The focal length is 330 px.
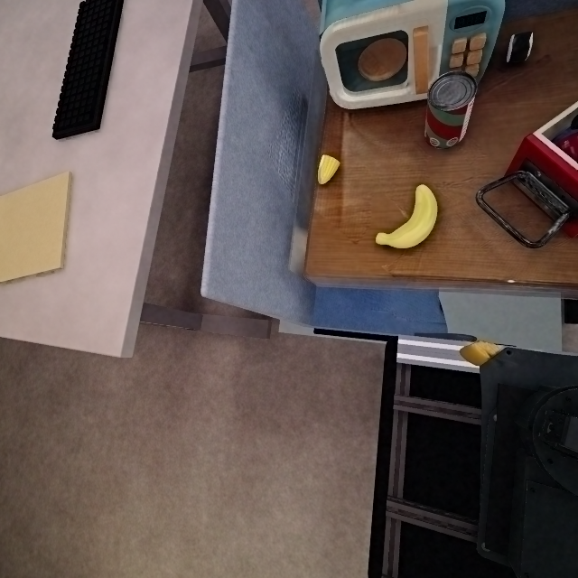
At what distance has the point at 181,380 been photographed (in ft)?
4.347

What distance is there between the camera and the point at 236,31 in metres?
0.473

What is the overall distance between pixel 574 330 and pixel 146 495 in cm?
157.1

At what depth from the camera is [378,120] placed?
1.723ft

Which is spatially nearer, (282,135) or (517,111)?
(517,111)

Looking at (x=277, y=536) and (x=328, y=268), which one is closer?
(x=328, y=268)

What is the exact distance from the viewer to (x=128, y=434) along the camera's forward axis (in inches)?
53.53

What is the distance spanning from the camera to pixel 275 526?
1.086 meters

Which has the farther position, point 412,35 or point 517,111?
point 517,111

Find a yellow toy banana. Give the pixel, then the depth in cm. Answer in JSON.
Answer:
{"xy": [424, 212], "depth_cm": 44.2}

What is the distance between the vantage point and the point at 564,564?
312mm

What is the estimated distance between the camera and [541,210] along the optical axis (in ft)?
1.375

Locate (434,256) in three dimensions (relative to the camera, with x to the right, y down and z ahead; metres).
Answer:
(0.204, -0.046, 0.454)

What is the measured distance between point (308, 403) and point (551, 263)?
882 mm

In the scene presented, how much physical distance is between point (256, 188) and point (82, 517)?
5.316 feet

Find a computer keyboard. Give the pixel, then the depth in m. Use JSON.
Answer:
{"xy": [77, 116], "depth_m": 0.685}

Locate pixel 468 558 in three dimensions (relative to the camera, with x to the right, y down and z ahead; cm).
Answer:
(22.5, 33.9, 40.9)

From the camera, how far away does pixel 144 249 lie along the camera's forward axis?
1.880 feet

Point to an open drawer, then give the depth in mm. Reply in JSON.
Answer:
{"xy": [554, 192], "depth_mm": 375}

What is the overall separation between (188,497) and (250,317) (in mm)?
705
